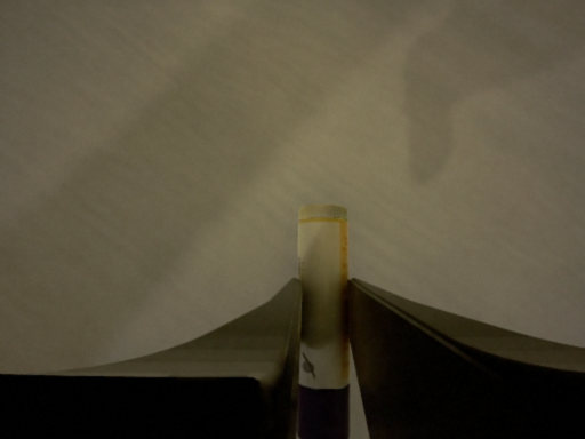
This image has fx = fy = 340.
Along the camera's viewing axis, the spot at pixel (570, 153) is 0.191 m out.
In this image, the depth of the spot at pixel (7, 364) is roughly 0.150 m.
Straight-line distance, the spot at pixel (186, 308) to the spot at pixel (163, 7): 0.160 m.
